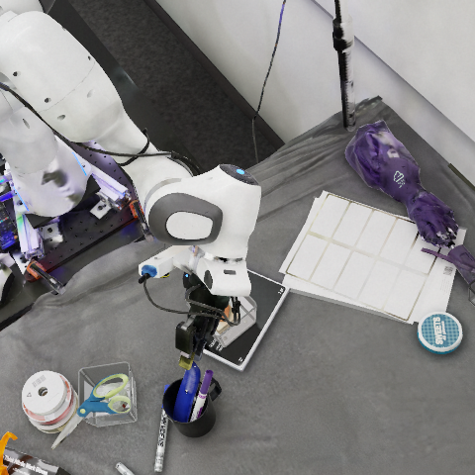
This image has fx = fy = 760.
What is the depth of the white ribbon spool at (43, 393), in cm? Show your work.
Actual size ≈ 8.0 cm
Edges: (30, 410), (58, 376)
Size in the image = √((58 - 30)² + (410 - 376)²) = 44 px
Distance = focal length · actual size / size in the image = 760 · 8.0 / 44 = 138.2 cm
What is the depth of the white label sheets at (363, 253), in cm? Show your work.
Actual size ≈ 27.7 cm
Edges: (301, 229), (432, 280)
Size in the image = √((432 - 301)² + (280 - 229)²) = 141 px
Distance = focal length · actual size / size in the image = 760 · 27.7 / 141 = 149.3 cm
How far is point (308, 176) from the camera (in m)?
1.643
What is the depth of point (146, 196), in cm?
117.4
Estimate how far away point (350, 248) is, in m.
1.525
